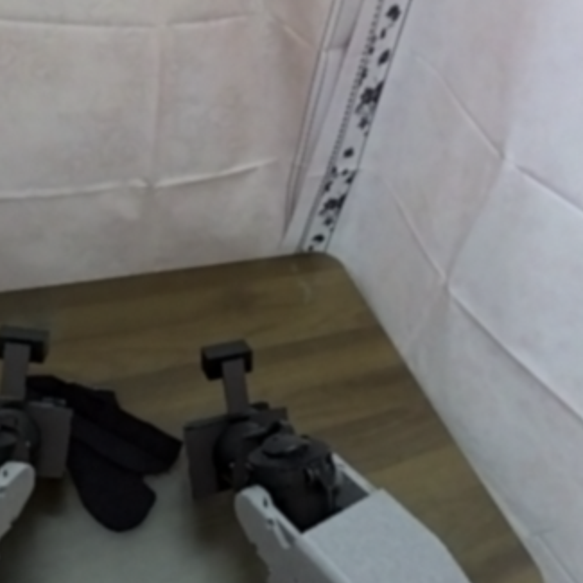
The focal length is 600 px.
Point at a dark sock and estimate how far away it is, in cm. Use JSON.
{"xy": [122, 497], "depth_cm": 63.7}
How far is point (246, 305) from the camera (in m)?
0.88
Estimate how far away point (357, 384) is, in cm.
83.5
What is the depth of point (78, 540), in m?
0.60
